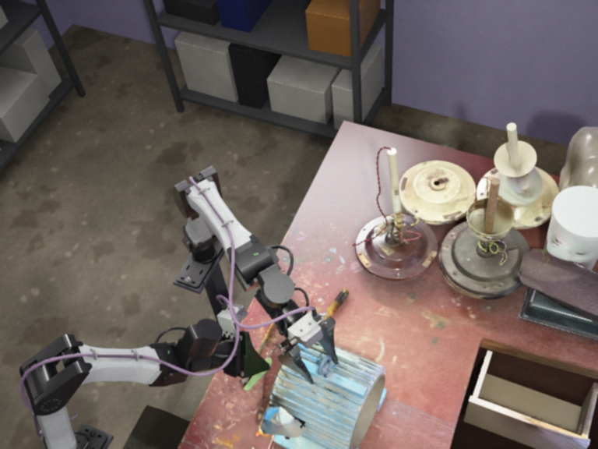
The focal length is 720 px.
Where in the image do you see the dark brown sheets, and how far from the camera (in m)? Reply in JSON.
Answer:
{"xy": [583, 288], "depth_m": 1.660}

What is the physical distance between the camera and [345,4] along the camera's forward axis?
294.4 centimetres

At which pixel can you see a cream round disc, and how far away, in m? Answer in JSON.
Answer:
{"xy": [446, 201], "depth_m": 1.865}

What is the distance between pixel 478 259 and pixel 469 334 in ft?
0.60

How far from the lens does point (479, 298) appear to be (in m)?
1.73

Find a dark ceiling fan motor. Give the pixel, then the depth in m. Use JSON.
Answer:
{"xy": [487, 245], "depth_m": 1.711}

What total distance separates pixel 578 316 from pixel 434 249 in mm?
370

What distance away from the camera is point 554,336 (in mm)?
1702

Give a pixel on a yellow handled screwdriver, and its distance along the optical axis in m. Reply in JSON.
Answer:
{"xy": [330, 311], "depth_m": 1.772}

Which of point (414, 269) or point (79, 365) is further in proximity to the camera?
point (414, 269)

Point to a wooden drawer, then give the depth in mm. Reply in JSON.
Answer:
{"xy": [551, 418], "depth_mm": 1805}

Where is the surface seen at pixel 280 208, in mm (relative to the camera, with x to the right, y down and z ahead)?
(-85, -74, 3336)

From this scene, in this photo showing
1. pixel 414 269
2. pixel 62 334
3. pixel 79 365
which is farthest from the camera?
pixel 62 334

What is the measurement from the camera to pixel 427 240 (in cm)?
182.5

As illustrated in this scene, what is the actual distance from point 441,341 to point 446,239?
258 mm

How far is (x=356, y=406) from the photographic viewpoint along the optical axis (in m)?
1.42

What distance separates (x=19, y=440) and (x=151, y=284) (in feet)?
2.66

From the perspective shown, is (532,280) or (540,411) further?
(540,411)

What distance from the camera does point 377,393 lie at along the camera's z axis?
1568 mm

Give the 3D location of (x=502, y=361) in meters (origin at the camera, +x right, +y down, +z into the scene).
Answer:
(0.512, 0.343, 1.810)

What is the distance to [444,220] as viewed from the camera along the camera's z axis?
1858 millimetres

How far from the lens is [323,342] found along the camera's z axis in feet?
4.67
